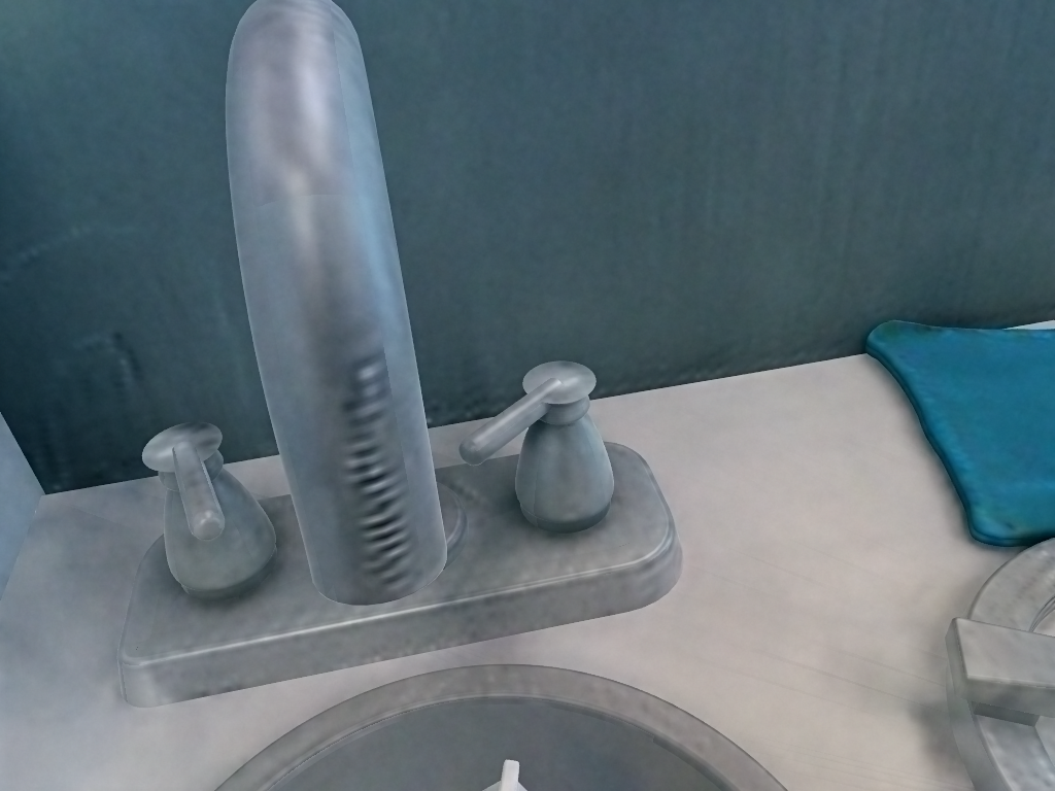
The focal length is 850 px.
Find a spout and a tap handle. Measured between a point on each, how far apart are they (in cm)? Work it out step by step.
Spout: at (375, 407), depth ≈ 10.6 cm
Tap handle: at (560, 469), depth ≈ 22.7 cm
Gap in the image plane ≈ 3.3 cm
Depth gap = 22.7 - 10.6 = 12.1 cm
Total distance = sqrt(gap in the image plane^2 + depth gap^2) = sqrt(3.3^2 + 12.1^2) = 12.5 cm
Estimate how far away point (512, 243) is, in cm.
27.2
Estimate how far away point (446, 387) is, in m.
0.30
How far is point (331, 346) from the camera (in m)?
0.10
